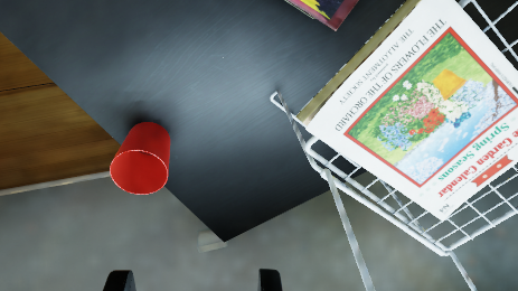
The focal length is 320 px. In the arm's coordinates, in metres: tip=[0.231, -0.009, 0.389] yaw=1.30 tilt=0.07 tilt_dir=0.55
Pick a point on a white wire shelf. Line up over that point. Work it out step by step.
White wire shelf: pixel (329, 178)
Going straight down, the gripper lands at: (208, 30)
Offset right in the image ≈ 0.105 m
Offset up in the image ≈ -0.074 m
Image right, in the arm's axes = (cos(yaw), sin(yaw)) = (cos(1.30), sin(1.30)) = (0.267, 0.964)
Image up, in the arm's axes = (-sin(yaw), cos(yaw)) = (-0.964, 0.267)
Move = offset right * image right + offset up * image up = 0.105 * (0.267, 0.964) + (-0.074) * (-0.964, 0.267) = (0.099, 0.081) m
Goal = tip + move = (0.231, -0.009) + (0.099, 0.081) = (0.330, 0.072) m
Length of the move = sqrt(0.099^2 + 0.081^2) = 0.128 m
Already lined up (within 0.02 m)? 0.128 >= 0.02, so no
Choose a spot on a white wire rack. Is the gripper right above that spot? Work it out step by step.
White wire rack: pixel (507, 215)
Going straight down, the gripper lands at: (208, 30)
Offset right in the image ≈ 0.327 m
Offset up in the image ≈ -0.159 m
Image right, in the arm's axes = (cos(yaw), sin(yaw)) = (cos(1.30), sin(1.30)) = (0.267, 0.964)
Image up, in the arm's axes = (-sin(yaw), cos(yaw)) = (-0.964, 0.267)
Move = offset right * image right + offset up * image up = 0.327 * (0.267, 0.964) + (-0.159) * (-0.964, 0.267) = (0.241, 0.273) m
Goal = tip + move = (0.231, -0.009) + (0.241, 0.273) = (0.472, 0.264) m
Length of the move = sqrt(0.241^2 + 0.273^2) = 0.364 m
Lined up (within 0.02 m)? 0.364 >= 0.02, so no
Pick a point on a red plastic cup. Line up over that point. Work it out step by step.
Red plastic cup: pixel (149, 143)
Going straight down, the gripper lands at: (208, 30)
Offset right in the image ≈ -0.082 m
Offset up in the image ≈ -0.130 m
Image right, in the arm's axes = (cos(yaw), sin(yaw)) = (cos(1.30), sin(1.30)) = (0.267, 0.964)
Image up, in the arm's axes = (-sin(yaw), cos(yaw)) = (-0.964, 0.267)
Move = offset right * image right + offset up * image up = -0.082 * (0.267, 0.964) + (-0.130) * (-0.964, 0.267) = (0.103, -0.114) m
Goal = tip + move = (0.231, -0.009) + (0.103, -0.114) = (0.334, -0.123) m
Length of the move = sqrt(0.103^2 + (-0.114)^2) = 0.154 m
Already lined up (within 0.02 m)? 0.154 >= 0.02, so no
